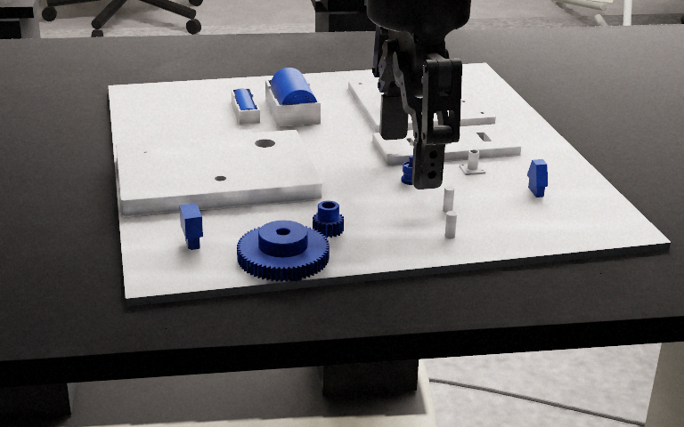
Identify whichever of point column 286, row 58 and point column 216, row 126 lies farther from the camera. point column 286, row 58
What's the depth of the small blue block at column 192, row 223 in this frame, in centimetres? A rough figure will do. 70
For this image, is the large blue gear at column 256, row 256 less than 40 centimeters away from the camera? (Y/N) N
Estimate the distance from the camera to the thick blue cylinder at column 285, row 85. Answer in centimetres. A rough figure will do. 91
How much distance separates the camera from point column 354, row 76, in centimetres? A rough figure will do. 102
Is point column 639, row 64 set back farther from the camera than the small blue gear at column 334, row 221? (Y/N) Y
